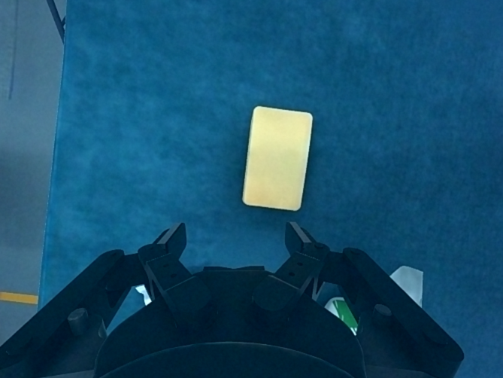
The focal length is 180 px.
- the spot at pixel (150, 135) L-R distance from jaws (cm; use signs: + is right): -11
- the spot at pixel (298, 80) L/R of the gripper: right
- gripper advance to level with the spot at pixel (298, 80) (cm): 12
- axial distance tip to the spot at pixel (150, 135) (cm): 10
